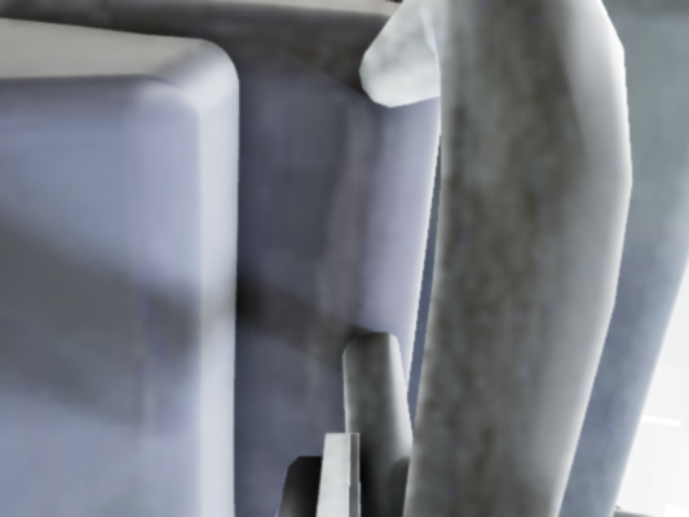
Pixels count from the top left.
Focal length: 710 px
Check: point 29,332 nearer than 7 cm to camera?
No
I want to know how far point 394,332 is from the camera. Answer in cm. Answer in a sentence.
Along the camera's viewing axis, point 394,332 is 17.1 cm out.
how far apart point 146,88 and point 334,228
Answer in cm. Answer in a sentence.
The actual distance between point 146,88 and point 334,228 is close to 5.6 cm.
Find the distance between point 334,228 and the camera. Answer in cm. Answer in a sentence.
From the viewpoint of this photo, point 334,228 is 15.9 cm away.
